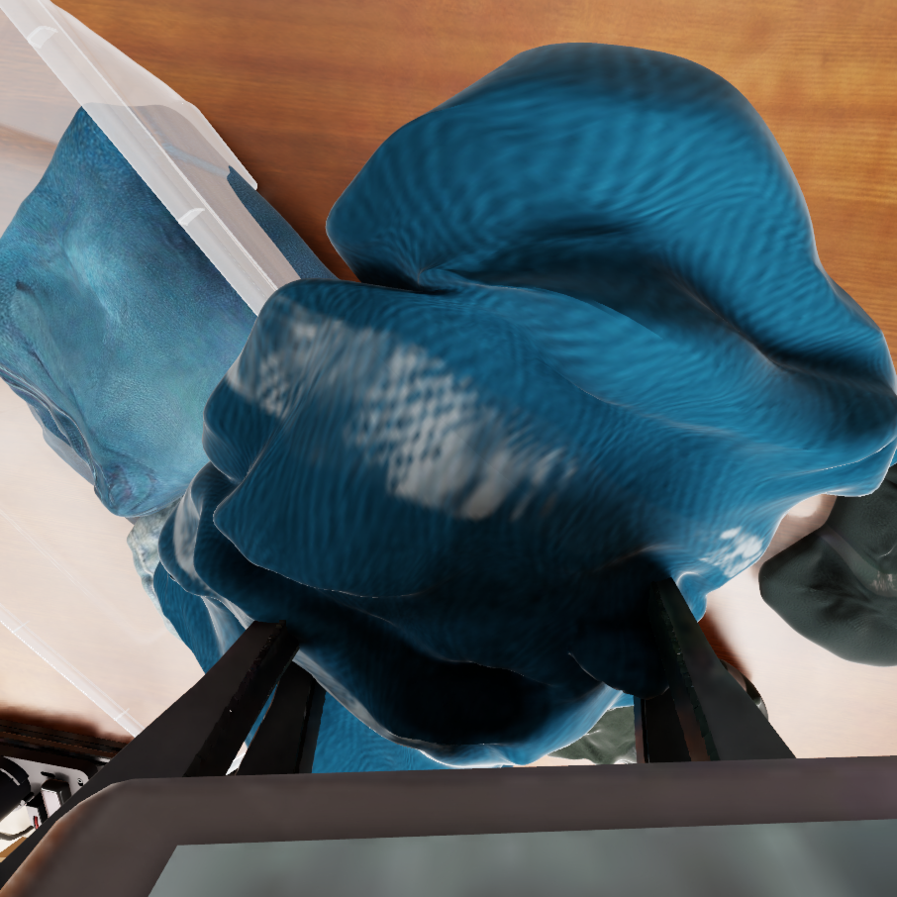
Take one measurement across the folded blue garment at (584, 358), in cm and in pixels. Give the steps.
Real size ≈ 12.6 cm
Edge pixels: (294, 636), (789, 163)
Size in the image = √((789 − 294)² + (636 − 163)²) = 685 px
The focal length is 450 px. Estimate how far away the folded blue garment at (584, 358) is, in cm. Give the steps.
Depth = focal length × real size ÷ size in the image = 450 × 12.6 ÷ 685 = 8.3 cm
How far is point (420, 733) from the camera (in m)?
0.106
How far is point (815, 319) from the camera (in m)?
0.087
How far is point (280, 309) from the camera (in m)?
0.085
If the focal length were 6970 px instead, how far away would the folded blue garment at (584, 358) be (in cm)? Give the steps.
Depth = focal length × real size ÷ size in the image = 6970 × 12.6 ÷ 685 = 128.2 cm
